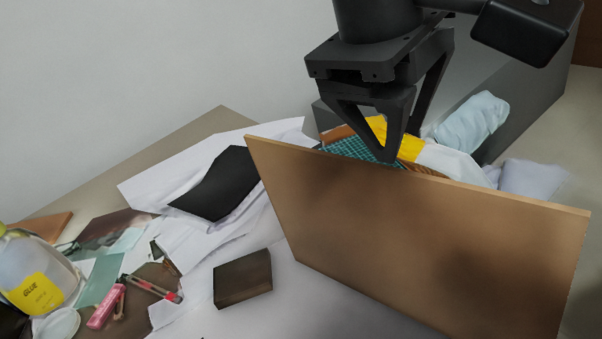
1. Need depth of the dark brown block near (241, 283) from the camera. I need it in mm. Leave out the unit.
566
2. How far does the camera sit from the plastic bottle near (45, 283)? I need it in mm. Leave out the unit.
622
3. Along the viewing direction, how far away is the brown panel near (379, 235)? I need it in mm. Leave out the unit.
405
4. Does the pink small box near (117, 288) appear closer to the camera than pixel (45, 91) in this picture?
Yep.
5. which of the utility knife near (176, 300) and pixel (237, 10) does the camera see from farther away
pixel (237, 10)
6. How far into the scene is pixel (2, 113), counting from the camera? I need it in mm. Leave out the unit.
1016
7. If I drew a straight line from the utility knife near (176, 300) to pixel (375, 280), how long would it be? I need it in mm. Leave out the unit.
326
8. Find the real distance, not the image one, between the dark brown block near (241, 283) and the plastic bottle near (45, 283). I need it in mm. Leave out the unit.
348
